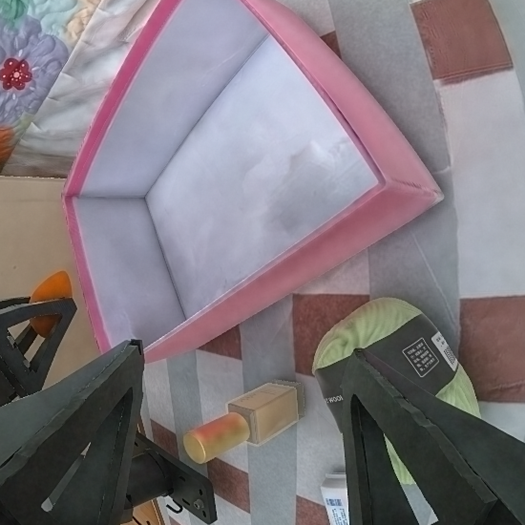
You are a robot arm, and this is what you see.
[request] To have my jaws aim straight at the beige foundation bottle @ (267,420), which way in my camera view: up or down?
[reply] Shift down, then it points at the beige foundation bottle @ (267,420).
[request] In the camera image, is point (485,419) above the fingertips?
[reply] No.
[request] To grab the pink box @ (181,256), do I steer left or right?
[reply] My answer: left.
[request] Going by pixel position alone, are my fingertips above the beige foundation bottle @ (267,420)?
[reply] Yes.
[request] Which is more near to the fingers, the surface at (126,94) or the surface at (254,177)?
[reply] The surface at (254,177) is the closer one.
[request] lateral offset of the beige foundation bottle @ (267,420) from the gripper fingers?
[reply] Something like 19 millimetres right.
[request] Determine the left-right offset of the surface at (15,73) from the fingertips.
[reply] It's 292 millimetres left.
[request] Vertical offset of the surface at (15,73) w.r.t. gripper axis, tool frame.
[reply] You need 120 millimetres up.
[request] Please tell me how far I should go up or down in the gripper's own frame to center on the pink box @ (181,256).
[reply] For the arm to point straight at the pink box @ (181,256), its up/down shift in the end effector's frame is 101 millimetres down.
